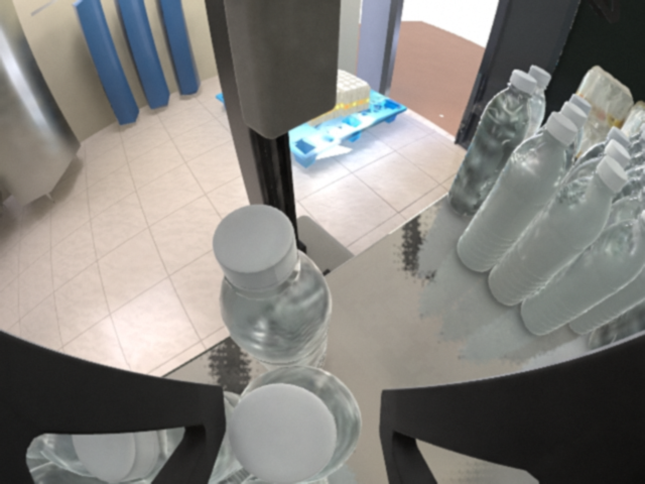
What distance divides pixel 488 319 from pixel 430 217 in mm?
155

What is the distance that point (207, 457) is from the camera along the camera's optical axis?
5.0cm

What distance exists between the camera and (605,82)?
1.928 ft

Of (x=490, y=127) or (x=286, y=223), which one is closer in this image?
(x=286, y=223)

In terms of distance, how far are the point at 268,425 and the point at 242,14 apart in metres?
0.42

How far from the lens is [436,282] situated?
0.32m

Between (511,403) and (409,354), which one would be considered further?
(409,354)

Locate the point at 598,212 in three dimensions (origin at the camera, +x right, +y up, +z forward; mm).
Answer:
(222, 24, 154)

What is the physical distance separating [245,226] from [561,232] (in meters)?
0.25

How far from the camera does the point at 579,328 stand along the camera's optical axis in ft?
0.83

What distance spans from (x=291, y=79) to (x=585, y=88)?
3.847 ft

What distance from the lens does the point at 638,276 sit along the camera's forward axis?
166 mm

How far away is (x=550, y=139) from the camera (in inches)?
6.76

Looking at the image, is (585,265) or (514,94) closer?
(585,265)

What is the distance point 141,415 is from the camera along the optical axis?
0.03 meters

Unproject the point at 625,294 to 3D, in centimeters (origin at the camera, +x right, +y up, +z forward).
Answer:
(33.1, -5.8, 18.4)

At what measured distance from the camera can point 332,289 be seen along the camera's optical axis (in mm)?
311
